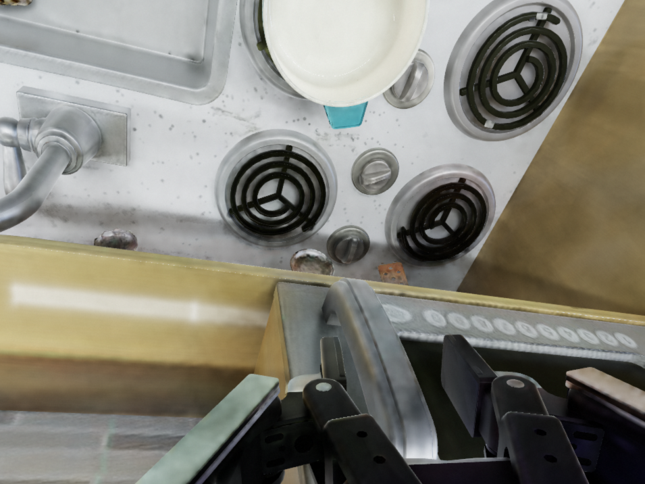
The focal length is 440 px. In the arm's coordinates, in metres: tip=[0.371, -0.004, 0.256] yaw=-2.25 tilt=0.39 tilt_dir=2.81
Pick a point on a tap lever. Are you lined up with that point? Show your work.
Tap lever: at (13, 172)
Going straight down, the gripper lands at: (290, 110)
Error right in the image: about -0.250 m
Error up in the image: about -0.015 m
Image right, in the arm's axes = (cos(yaw), sin(yaw)) = (cos(-2.25), sin(-2.25)) = (-0.628, -0.778)
Image up, in the arm's axes = (-sin(yaw), cos(yaw)) = (0.778, -0.628)
Move = error right * image right + error up * image up = -0.250 * (-0.628, -0.778) + (-0.015) * (0.778, -0.628) = (0.145, 0.204) m
Target = tip + move = (0.371, -0.004) + (0.145, 0.204) = (0.516, 0.200) m
Distance to move = sqrt(0.145^2 + 0.204^2) = 0.250 m
Lined up (within 0.02 m)? 0.250 >= 0.02, so no
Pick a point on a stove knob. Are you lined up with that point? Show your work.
Stove knob: at (368, 174)
Going straight down, the gripper lands at: (290, 110)
Error right in the image: about 0.079 m
Error up in the image: about -0.069 m
Image right, in the arm's axes = (cos(yaw), sin(yaw)) = (cos(-2.25), sin(-2.25)) = (-0.628, -0.778)
Image up, in the arm's axes = (-sin(yaw), cos(yaw)) = (0.778, -0.628)
Move = error right * image right + error up * image up = 0.079 * (-0.628, -0.778) + (-0.069) * (0.778, -0.628) = (-0.103, -0.018) m
Target = tip + move = (0.371, -0.004) + (-0.103, -0.018) = (0.268, -0.022) m
Distance to move = sqrt((-0.103)^2 + (-0.018)^2) = 0.105 m
Lined up (within 0.02 m)? 0.105 >= 0.02, so no
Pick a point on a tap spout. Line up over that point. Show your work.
Tap spout: at (4, 208)
Going straight down, the gripper lands at: (290, 110)
Error right in the image: about -0.204 m
Error up in the image: about 0.006 m, ignoring height (the point only appears below the landing spot because of the viewpoint)
Image right, in the arm's axes = (cos(yaw), sin(yaw)) = (cos(-2.25), sin(-2.25)) = (-0.628, -0.778)
Image up, in the arm's axes = (-sin(yaw), cos(yaw)) = (0.778, -0.628)
Move = error right * image right + error up * image up = -0.204 * (-0.628, -0.778) + 0.006 * (0.778, -0.628) = (0.133, 0.155) m
Target = tip + move = (0.371, -0.004) + (0.133, 0.155) = (0.504, 0.151) m
Distance to move = sqrt(0.133^2 + 0.155^2) = 0.204 m
Already lined up (within 0.02 m)? 0.204 >= 0.02, so no
